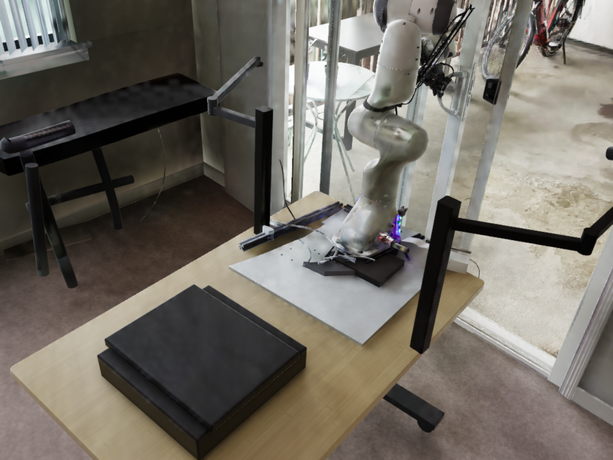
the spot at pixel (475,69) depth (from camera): 7 ft
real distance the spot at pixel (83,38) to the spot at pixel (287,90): 3 ft
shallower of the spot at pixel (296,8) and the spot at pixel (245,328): the spot at pixel (245,328)
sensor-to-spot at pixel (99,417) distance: 4 ft
